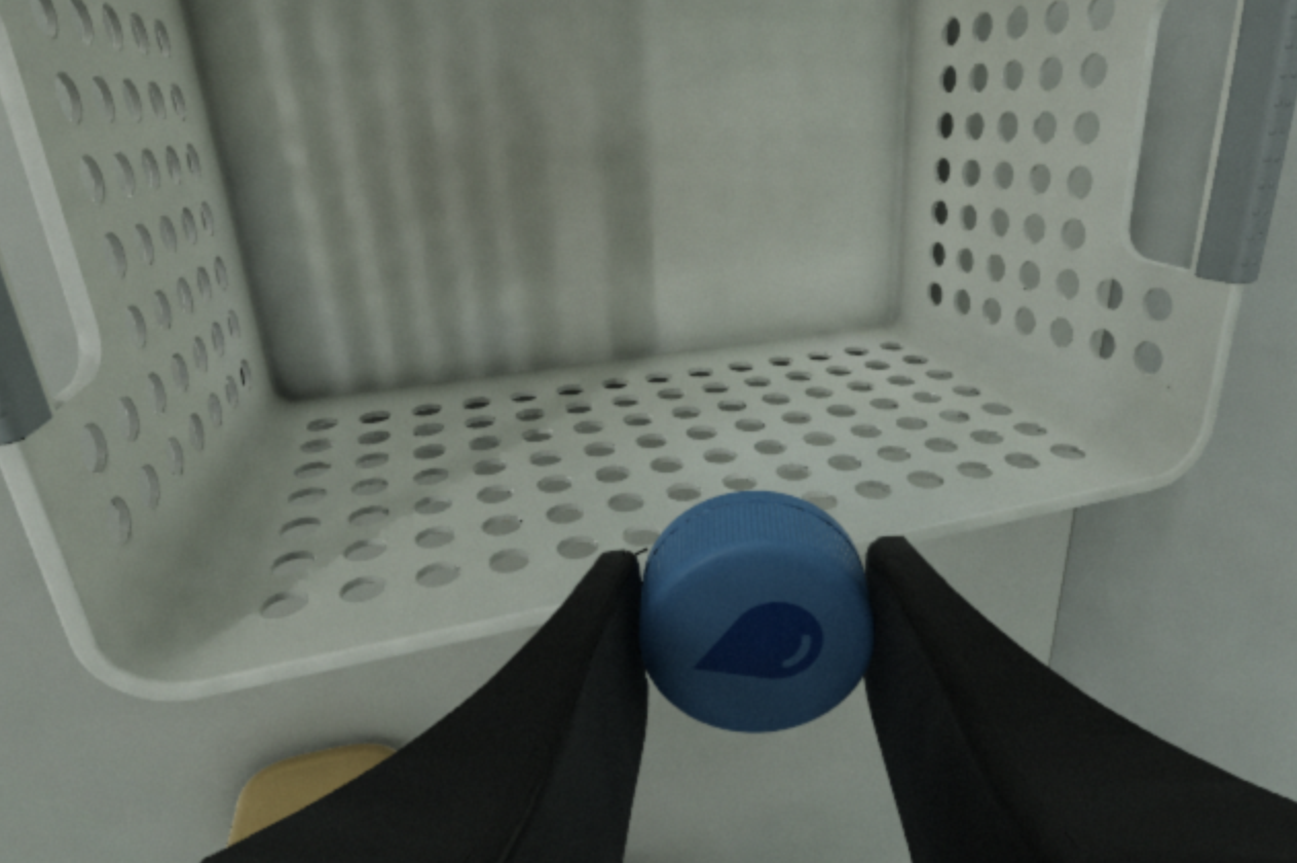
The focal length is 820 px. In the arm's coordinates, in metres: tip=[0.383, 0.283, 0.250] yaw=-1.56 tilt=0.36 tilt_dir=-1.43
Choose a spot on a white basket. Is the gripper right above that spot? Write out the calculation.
White basket: pixel (767, 114)
Where the gripper would land: (551, 312)
Gap right in the picture ≈ 0.083 m
Gap up in the picture ≈ 0.062 m
Picture right, in the arm's axes = (cos(yaw), sin(yaw)) = (cos(-1.56), sin(-1.56)) = (0.011, -1.000)
Picture up, in the arm's axes = (-sin(yaw), cos(yaw)) = (1.000, 0.011)
Move = gap right × picture right + gap up × picture up = 0.083 × (0.011, -1.000) + 0.062 × (1.000, 0.011) = (0.063, -0.082) m
Target = tip + move = (0.383, 0.283) + (0.063, -0.082) = (0.446, 0.201) m
Distance to move = √(0.063² + (-0.082)²) = 0.103 m
Lined up (within 0.02 m)? 0.103 ≥ 0.02, so no
